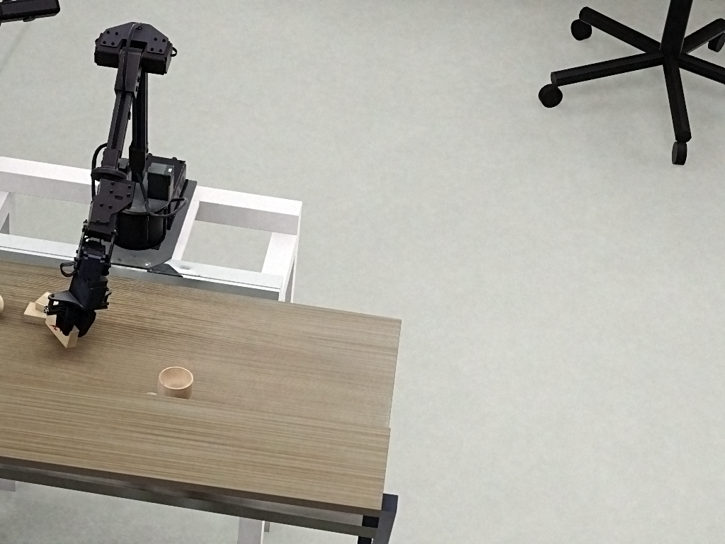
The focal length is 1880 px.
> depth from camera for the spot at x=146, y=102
about 9.0 ft
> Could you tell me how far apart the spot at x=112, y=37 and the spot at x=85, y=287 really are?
about 1.2 ft
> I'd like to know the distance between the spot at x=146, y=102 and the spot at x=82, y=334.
about 1.2 ft
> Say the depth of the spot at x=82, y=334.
about 8.6 ft
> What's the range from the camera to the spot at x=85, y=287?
about 8.4 ft
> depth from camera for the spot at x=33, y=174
about 9.9 ft
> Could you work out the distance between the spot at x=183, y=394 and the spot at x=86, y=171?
about 2.0 ft
